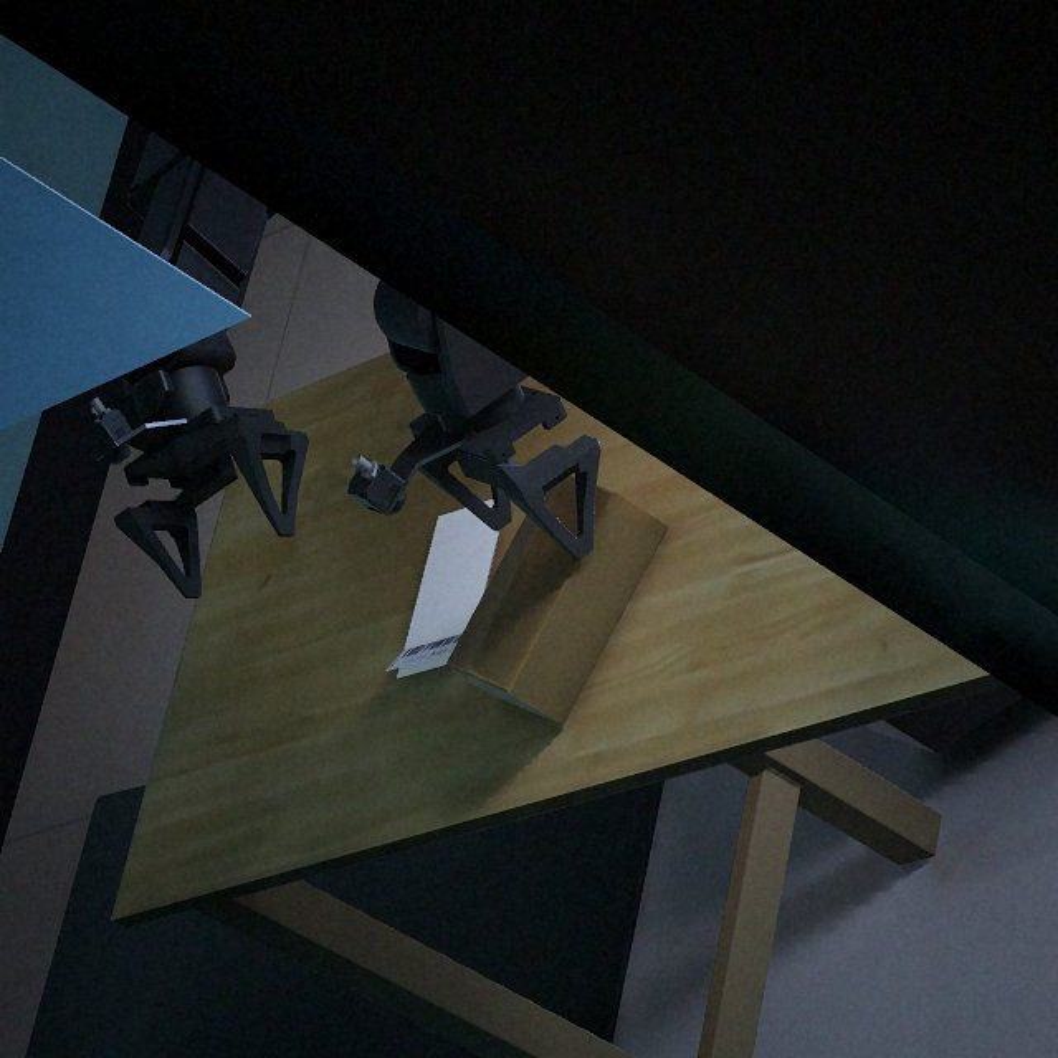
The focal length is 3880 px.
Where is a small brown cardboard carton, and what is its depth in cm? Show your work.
Pixel: (533, 617)
Edge pixels: (502, 699), (613, 492)
Size in pixels = sqrt((613 - 502)^2 + (699 - 492)^2) = 235 px
True size ≈ 15.3 cm
Distance from the camera = focal length * true size / size in pixels = 3880 * 15.3 / 235 = 252.6 cm
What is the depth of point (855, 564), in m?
1.77
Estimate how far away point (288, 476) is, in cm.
274.6
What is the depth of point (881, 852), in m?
3.39
